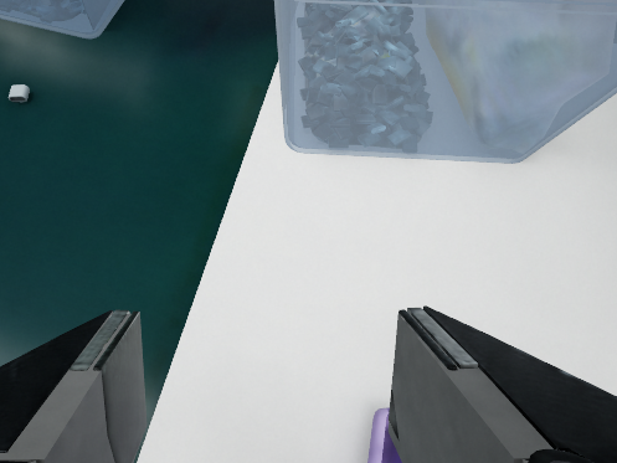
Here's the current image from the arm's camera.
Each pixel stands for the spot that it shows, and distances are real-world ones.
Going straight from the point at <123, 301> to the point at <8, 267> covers 6.4 cm.
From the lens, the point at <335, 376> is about 18.6 cm away.
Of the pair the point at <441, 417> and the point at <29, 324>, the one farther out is the point at <29, 324>.
